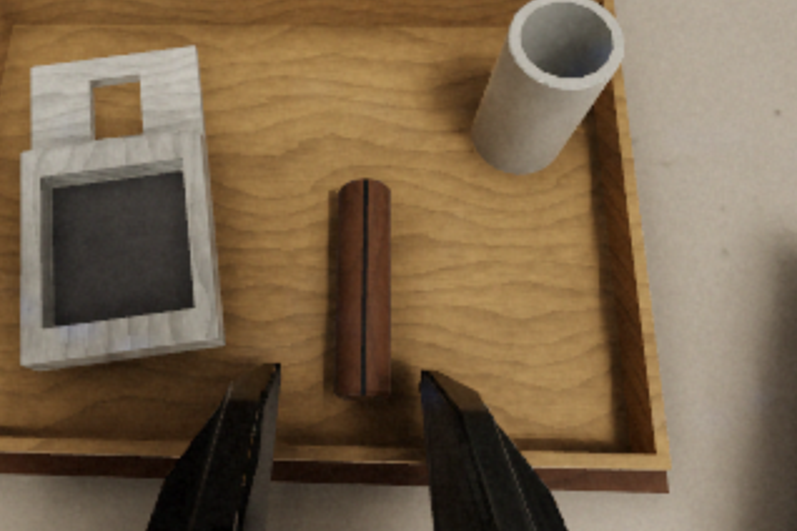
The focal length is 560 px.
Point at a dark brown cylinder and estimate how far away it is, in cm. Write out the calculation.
Position in the image: (354, 266)
Edge pixels: (362, 178), (362, 400)
Apparent span = 400 - 178 = 222 px
Actual span ≈ 5.3 cm
Distance = focal length × actual span / apparent span = 560 × 5.3 / 222 = 13.4 cm
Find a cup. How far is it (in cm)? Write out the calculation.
Position in the image: (542, 98)
Edge pixels: (498, 53), (585, 111)
Apparent span = √((585 - 498)² + (111 - 53)²) = 105 px
Actual span ≈ 2.3 cm
Distance = focal length × actual span / apparent span = 560 × 2.3 / 105 = 12.3 cm
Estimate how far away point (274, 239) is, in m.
0.14
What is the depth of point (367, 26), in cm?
16.0
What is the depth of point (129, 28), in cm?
16.1
